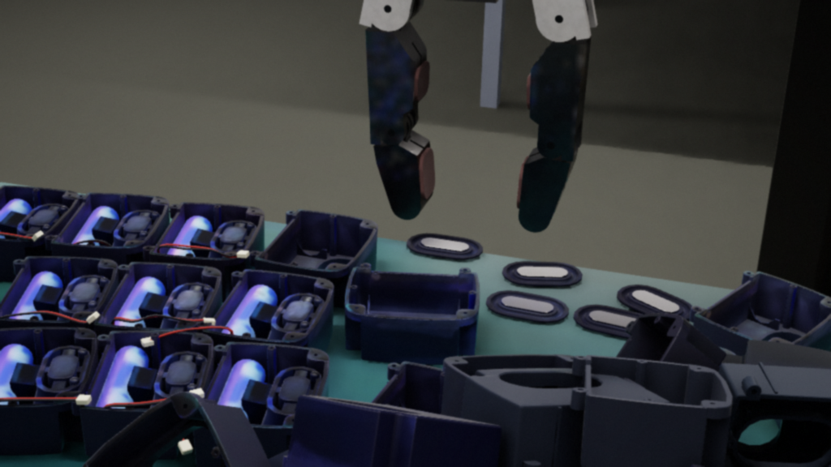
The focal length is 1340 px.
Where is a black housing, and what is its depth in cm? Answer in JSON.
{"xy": [136, 439], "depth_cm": 57.9}
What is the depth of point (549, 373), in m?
0.594
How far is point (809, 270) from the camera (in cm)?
143.8
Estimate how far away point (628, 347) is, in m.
0.663
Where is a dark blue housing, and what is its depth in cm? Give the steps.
Location: (444, 320)
Edges: (345, 311), (478, 317)
Size in the image = sqrt((478 - 345)**2 + (317 - 311)**2) = 133 px
Real size ~ 7.5 cm
Distance from the camera = focal length * real size / size in the image = 1340 * 7.5 / 133 = 75.6 cm
